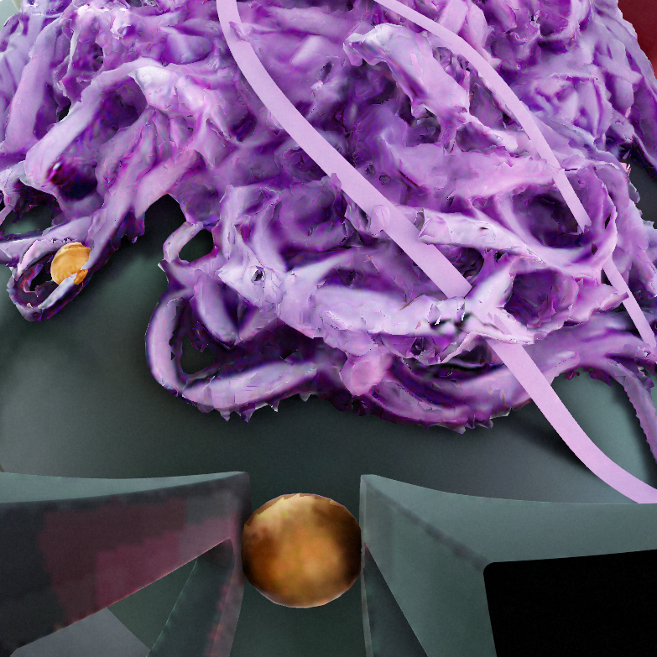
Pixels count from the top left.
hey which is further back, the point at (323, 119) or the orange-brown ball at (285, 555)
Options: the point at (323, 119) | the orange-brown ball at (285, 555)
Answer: the point at (323, 119)
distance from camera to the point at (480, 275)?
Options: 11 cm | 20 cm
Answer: 11 cm
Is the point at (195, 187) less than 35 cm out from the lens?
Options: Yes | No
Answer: Yes
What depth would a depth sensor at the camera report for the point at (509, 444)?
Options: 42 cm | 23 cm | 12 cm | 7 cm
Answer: 12 cm
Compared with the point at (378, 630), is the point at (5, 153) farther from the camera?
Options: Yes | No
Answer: Yes
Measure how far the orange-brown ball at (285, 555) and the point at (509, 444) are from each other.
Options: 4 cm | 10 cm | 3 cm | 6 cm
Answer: 10 cm
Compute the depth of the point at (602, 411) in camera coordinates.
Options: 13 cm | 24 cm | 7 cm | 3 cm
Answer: 13 cm
